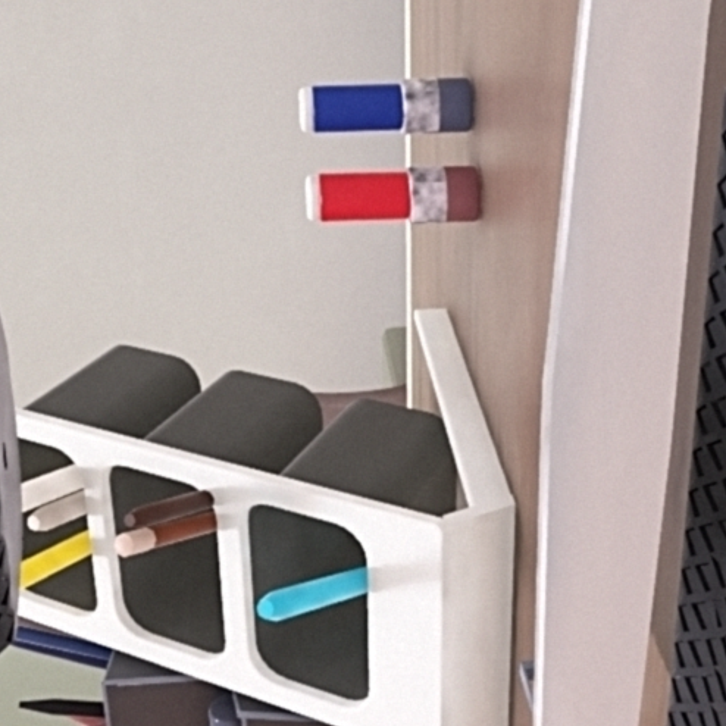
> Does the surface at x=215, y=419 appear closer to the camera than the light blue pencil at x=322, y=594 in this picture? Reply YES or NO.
NO
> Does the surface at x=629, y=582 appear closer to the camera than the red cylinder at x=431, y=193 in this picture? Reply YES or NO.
YES
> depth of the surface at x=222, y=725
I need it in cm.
The depth of the surface at x=222, y=725 is 51.3 centimeters.
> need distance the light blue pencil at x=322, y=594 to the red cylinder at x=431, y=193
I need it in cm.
The vector from the light blue pencil at x=322, y=594 to the red cylinder at x=431, y=193 has a length of 15.1 centimeters.
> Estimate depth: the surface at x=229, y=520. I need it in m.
The distance between the lens and the surface at x=229, y=520 is 0.474 meters.
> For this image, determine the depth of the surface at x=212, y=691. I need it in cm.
The depth of the surface at x=212, y=691 is 53.4 centimeters.
